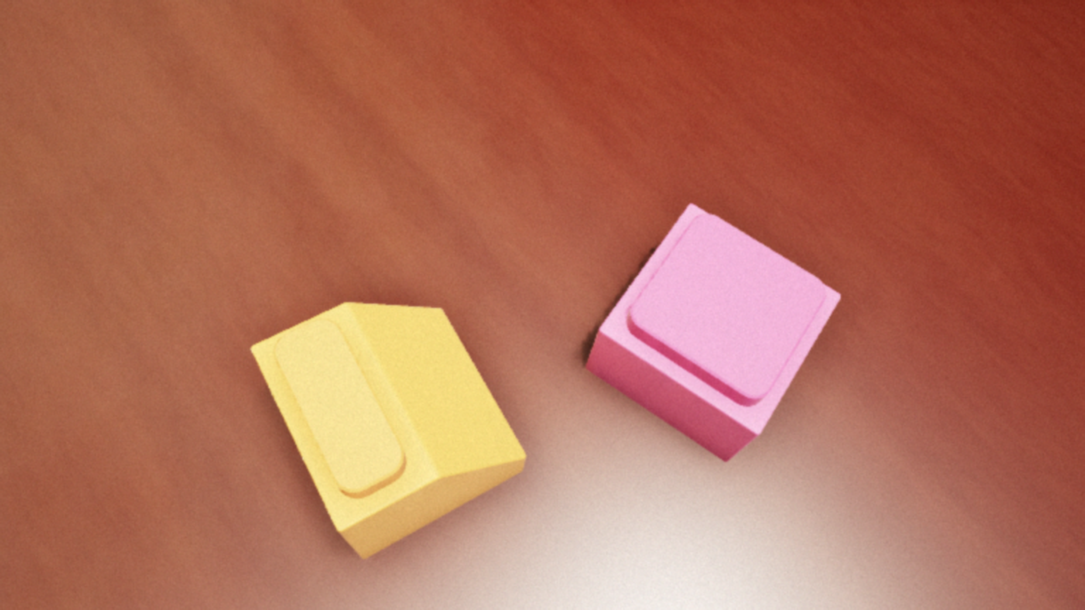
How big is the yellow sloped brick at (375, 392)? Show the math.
Real size: about 4.0 cm
Opposite edges: (329, 309), (444, 515)
Size in pixels = sqrt((444 - 329)^2 + (515 - 309)^2) = 236 px
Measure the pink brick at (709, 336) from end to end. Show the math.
Real size: about 3.7 cm
Opposite edges: (656, 416), (768, 248)
Size in pixels = sqrt((768 - 656)^2 + (416 - 248)^2) = 202 px
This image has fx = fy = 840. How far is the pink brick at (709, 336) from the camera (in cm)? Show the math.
Distance = focal length * real size / size in pixels = 840 * 3.7 / 202 = 15.4 cm
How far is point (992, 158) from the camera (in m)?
0.188
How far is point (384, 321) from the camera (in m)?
0.135
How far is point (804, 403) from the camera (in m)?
0.160
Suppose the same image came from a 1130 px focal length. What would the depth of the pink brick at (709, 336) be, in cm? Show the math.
Distance = focal length * real size / size in pixels = 1130 * 3.7 / 202 = 20.7 cm
